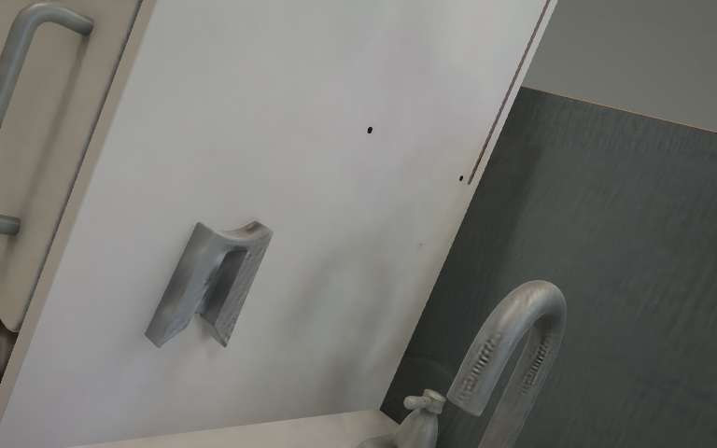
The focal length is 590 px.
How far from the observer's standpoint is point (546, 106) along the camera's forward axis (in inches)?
19.72

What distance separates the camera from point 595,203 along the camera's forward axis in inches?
18.35

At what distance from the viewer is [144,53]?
246mm

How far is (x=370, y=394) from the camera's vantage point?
0.482 m

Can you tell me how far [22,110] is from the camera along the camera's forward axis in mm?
303

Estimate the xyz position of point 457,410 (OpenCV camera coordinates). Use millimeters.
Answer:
(88, 165, 517)

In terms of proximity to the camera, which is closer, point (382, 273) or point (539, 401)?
point (382, 273)

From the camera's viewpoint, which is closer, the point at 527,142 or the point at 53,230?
the point at 53,230

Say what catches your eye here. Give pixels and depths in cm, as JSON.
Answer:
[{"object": "spout", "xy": [510, 329], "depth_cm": 29.2}, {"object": "tap handle", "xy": [428, 409], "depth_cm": 39.4}]

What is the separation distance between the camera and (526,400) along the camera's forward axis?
356mm

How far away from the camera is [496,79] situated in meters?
0.448

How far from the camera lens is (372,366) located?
0.469m

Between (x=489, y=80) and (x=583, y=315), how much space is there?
0.197 m

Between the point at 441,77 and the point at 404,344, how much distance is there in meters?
0.224

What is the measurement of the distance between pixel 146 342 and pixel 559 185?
1.132 ft

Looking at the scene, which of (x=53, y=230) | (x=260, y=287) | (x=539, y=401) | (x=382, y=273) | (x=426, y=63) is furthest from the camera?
(x=539, y=401)

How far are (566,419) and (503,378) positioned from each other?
0.058m

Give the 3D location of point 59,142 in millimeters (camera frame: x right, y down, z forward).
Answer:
(-139, -38, 272)
